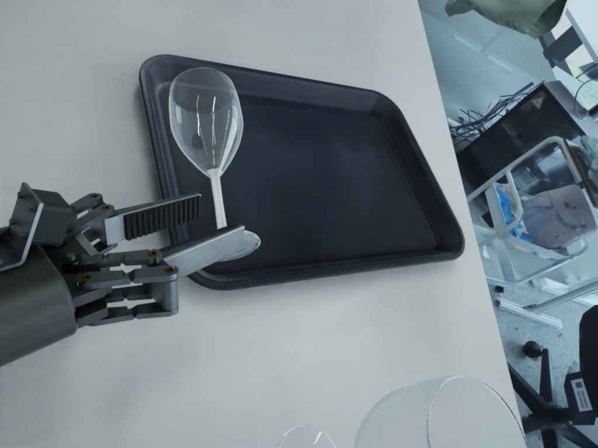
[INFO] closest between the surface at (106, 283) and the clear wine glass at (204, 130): The surface at (106, 283)
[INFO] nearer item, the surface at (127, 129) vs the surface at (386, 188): The surface at (127, 129)
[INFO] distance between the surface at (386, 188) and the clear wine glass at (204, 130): 11.5 inches
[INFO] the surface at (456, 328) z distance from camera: 20.9 inches
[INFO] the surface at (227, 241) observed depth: 11.7 inches
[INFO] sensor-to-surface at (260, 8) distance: 27.3 inches
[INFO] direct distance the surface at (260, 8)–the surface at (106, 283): 23.9 inches
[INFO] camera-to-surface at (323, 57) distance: 27.8 inches
